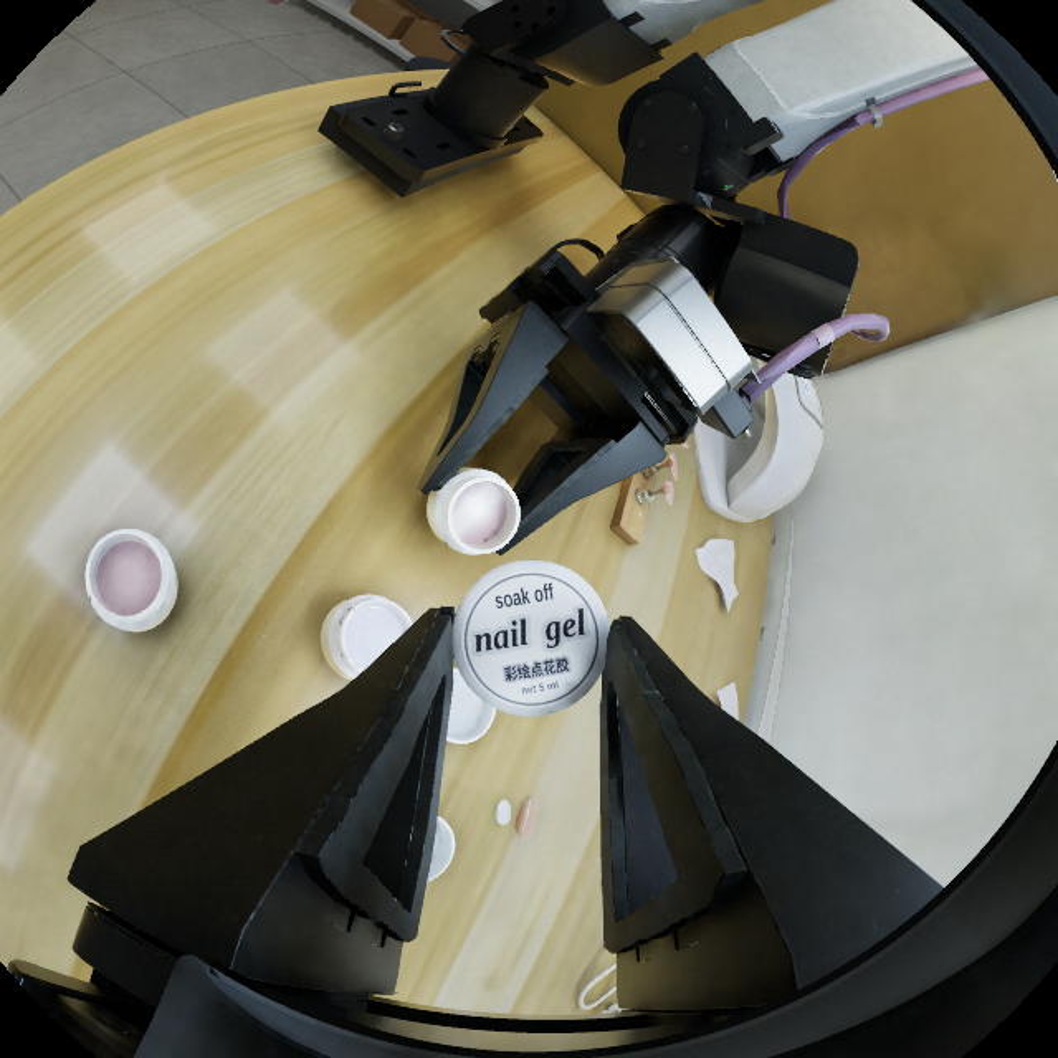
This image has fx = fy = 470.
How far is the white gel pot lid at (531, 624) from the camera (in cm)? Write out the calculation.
True span: about 3.3 cm
Endpoints: (531, 558), (531, 715)
Span in pixels = 715 - 558 = 157 px
Depth = focal length * true span / span in pixels = 470 * 3.3 / 157 = 9.9 cm
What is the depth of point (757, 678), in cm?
36.3
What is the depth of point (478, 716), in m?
0.199
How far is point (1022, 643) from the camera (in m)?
0.190
